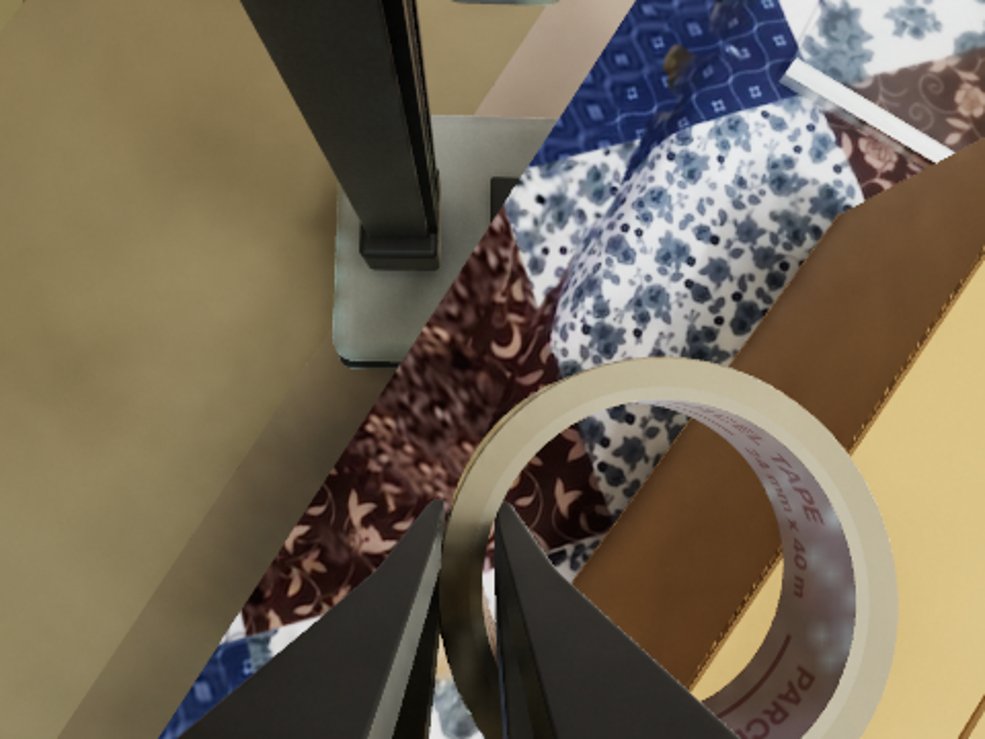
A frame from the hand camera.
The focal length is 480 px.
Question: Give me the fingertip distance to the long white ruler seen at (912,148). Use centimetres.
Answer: about 37.0 cm

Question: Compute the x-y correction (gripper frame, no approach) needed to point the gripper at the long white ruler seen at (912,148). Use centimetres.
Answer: right by 27.1 cm / up by 7.9 cm

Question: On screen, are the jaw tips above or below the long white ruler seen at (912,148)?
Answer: below

